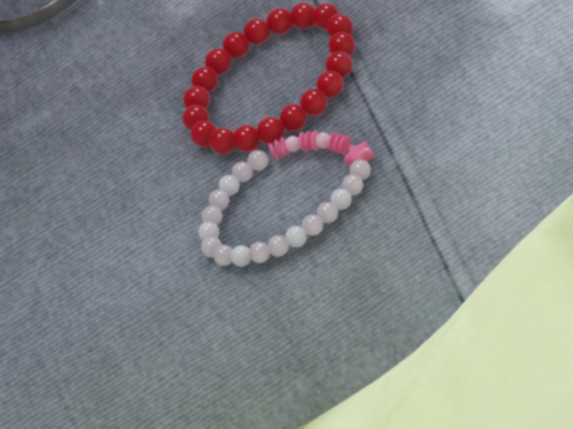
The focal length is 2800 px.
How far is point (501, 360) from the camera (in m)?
0.804
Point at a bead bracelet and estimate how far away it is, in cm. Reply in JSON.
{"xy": [297, 239], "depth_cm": 94.6}
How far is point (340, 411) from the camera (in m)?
0.864
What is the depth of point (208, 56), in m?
1.012
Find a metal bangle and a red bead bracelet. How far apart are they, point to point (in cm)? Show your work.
Metal bangle: at (16, 26), depth ≈ 106.3 cm
Red bead bracelet: at (220, 136), depth ≈ 98.5 cm
Offset across the image ≈ 9.2 cm
Depth offset = 106.3 - 98.5 = 7.8 cm
Total distance = sqrt(offset across the image^2 + depth offset^2) = sqrt(9.2^2 + 7.8^2) = 12.1 cm
